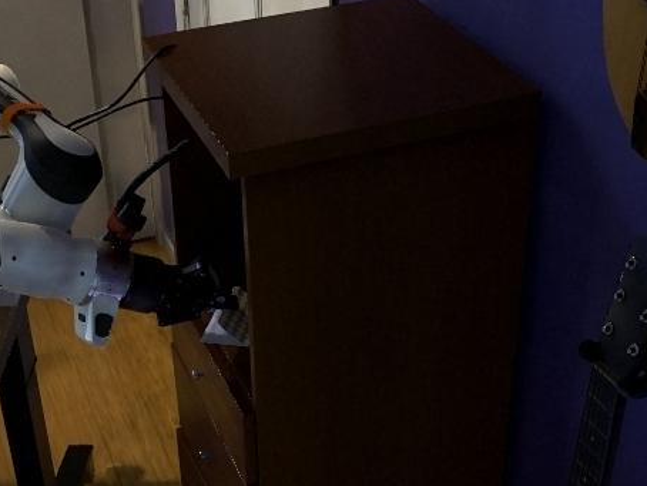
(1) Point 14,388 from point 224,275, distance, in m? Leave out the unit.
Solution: 0.76
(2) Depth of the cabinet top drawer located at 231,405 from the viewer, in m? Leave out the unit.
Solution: 1.57
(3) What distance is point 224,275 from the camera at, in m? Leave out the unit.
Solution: 1.78
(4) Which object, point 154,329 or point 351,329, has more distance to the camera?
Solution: point 154,329
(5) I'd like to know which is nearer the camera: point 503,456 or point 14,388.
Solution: point 503,456
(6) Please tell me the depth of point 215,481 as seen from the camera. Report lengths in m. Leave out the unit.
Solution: 1.78
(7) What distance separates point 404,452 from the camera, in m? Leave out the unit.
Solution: 1.67
